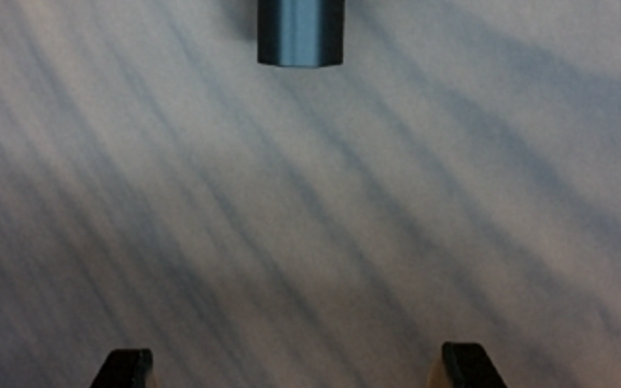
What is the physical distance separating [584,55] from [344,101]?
0.124 ft

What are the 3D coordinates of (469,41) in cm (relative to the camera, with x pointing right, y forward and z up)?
(2.4, 17.8, 2.3)

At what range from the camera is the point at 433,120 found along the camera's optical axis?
181 mm

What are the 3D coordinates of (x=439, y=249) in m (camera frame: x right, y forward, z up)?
(0.021, 0.186, -0.009)

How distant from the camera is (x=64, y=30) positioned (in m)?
0.177

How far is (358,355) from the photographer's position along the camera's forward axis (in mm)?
190

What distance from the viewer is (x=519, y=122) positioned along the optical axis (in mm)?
181

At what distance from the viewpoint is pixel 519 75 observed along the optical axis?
17.9 centimetres

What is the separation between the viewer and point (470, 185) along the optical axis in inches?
7.22

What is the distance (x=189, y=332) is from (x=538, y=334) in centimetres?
5.7

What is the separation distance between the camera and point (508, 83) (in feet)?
0.589

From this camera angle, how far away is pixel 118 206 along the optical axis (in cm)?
18.3

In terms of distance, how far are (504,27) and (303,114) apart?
34mm

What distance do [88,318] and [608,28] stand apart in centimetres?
9.4

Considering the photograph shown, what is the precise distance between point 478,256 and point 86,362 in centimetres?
6.6

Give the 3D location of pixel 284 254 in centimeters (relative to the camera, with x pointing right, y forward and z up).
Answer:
(-0.4, 18.6, -1.0)

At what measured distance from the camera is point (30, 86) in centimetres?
17.9
